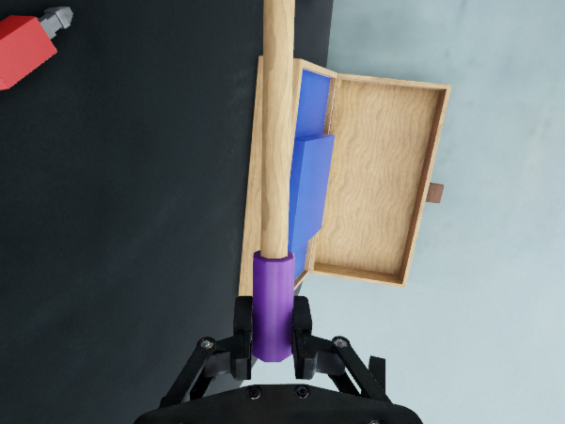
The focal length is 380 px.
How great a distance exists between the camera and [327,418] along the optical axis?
0.118m

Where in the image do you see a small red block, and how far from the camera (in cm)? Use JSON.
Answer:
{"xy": [7, 46], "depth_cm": 13.3}

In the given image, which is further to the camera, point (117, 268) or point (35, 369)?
point (117, 268)

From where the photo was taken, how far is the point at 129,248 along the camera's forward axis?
0.770ft

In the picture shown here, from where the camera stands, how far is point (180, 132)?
0.258 m

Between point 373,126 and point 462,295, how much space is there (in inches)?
12.15

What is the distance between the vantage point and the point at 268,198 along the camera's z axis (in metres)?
0.155

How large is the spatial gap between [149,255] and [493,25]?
470mm

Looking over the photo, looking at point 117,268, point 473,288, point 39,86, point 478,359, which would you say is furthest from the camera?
point 478,359

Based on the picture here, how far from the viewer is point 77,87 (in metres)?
0.178

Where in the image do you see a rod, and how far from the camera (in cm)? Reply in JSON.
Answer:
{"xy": [275, 81], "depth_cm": 14.4}

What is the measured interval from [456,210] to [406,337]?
245mm

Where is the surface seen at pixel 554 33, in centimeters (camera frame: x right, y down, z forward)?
(31.1, -20.5, 43.5)

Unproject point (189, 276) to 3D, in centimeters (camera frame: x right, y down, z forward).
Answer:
(-7.6, 5.3, 30.8)

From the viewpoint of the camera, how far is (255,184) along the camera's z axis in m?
0.366

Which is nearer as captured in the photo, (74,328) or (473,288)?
(74,328)

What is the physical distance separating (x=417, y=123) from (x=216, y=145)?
0.280 meters

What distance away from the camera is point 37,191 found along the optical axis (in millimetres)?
170

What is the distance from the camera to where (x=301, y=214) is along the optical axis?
383 millimetres
